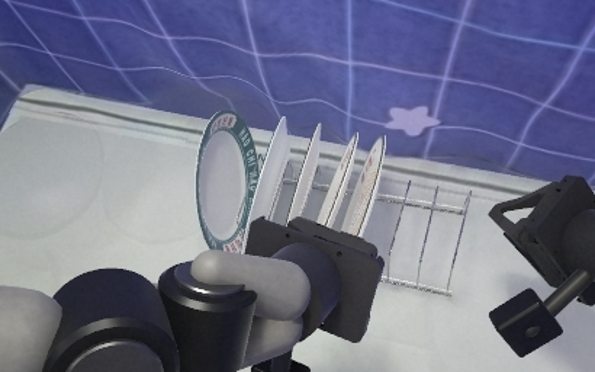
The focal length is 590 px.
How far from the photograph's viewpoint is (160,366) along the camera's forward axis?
0.28 m

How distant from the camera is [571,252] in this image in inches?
18.62

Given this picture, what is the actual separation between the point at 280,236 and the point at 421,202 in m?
0.36

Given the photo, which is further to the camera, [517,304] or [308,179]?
[308,179]

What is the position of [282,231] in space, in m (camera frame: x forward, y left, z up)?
(0.430, 0.011, -0.033)

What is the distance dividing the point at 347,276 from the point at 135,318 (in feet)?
0.58

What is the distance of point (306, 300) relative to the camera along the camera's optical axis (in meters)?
0.37

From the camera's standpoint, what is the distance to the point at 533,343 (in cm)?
47.1

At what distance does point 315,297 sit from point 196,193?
0.28 metres

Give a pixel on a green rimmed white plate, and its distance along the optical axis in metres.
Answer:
(264, 199), 0.633 metres

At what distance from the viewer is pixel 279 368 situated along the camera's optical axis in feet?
1.41

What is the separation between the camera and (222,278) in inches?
13.10

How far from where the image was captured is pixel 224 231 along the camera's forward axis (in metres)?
0.72

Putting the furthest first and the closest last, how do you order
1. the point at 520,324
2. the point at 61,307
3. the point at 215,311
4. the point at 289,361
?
the point at 520,324, the point at 289,361, the point at 215,311, the point at 61,307

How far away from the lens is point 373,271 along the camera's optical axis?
40.9cm

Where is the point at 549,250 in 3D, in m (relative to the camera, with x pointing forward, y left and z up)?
(0.476, -0.204, -0.052)

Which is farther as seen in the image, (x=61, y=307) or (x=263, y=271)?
(x=263, y=271)

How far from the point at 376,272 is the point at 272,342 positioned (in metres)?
0.09
